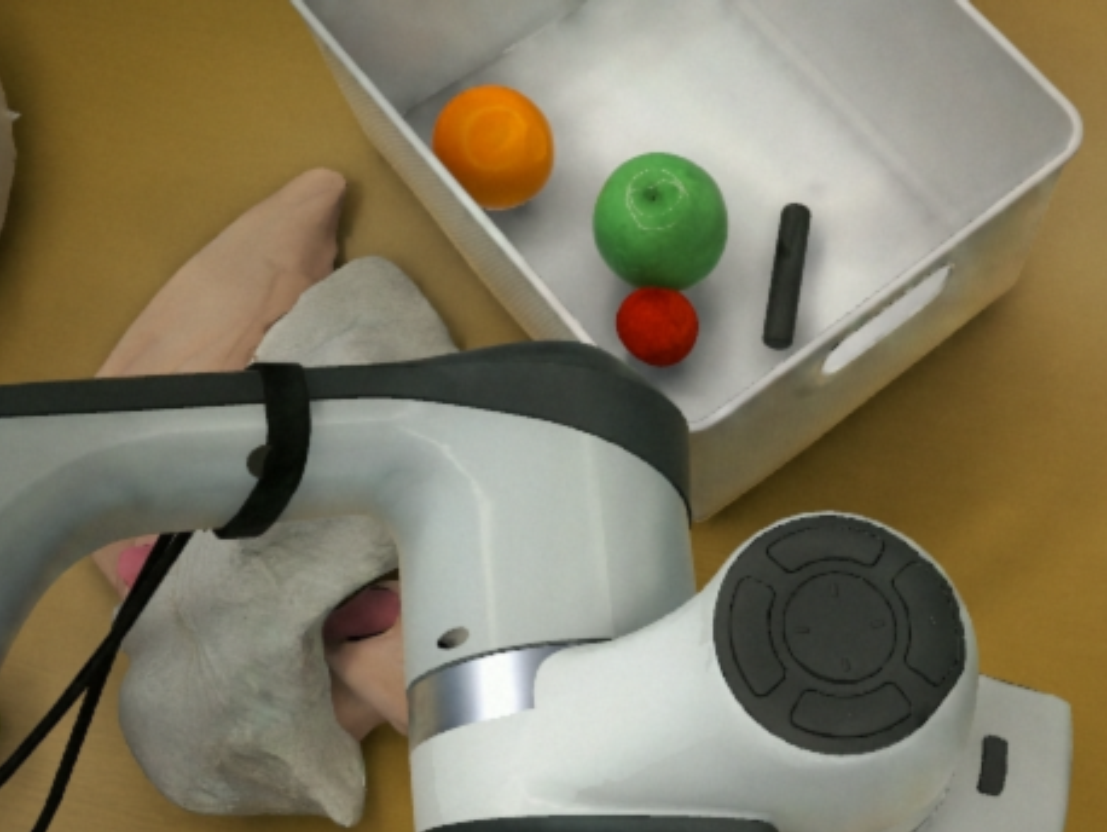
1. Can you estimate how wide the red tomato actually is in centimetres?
4.8 cm
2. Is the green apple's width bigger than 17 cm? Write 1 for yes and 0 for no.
0
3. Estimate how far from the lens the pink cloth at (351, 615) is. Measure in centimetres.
89.2 cm
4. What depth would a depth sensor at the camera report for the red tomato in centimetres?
93.4 cm
